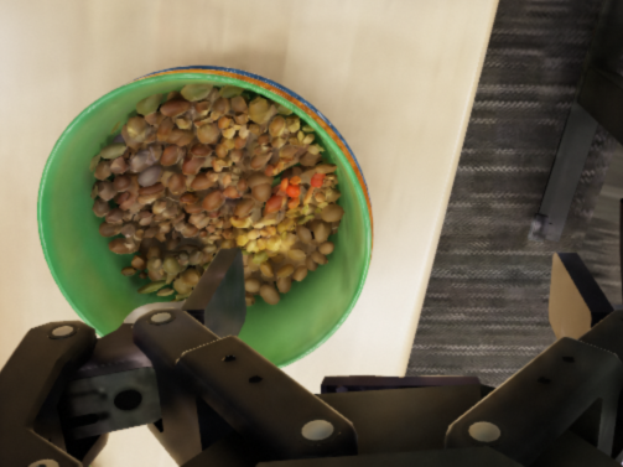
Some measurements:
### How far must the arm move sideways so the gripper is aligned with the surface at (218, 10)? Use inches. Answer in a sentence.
With respect to the gripper tips, the lateral displacement of the surface at (218, 10) is 2.8 in left.

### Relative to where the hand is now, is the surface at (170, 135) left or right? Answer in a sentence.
To reach the surface at (170, 135), the hand has to go left.

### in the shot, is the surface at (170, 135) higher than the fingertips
Yes.

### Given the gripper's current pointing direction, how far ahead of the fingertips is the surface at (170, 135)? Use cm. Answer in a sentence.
In the pointing direction, the distance still to close between the jaws and the surface at (170, 135) is 7.0 cm.

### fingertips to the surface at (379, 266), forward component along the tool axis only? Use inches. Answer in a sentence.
The axial distance from the jaws to the surface at (379, 266) is 4.3 in.

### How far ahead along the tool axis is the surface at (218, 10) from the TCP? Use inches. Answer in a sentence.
The along-axis distance from the fingertips to the surface at (218, 10) works out to 4.1 in.

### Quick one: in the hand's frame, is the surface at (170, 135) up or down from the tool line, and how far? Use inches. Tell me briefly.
It's 0.9 in up.

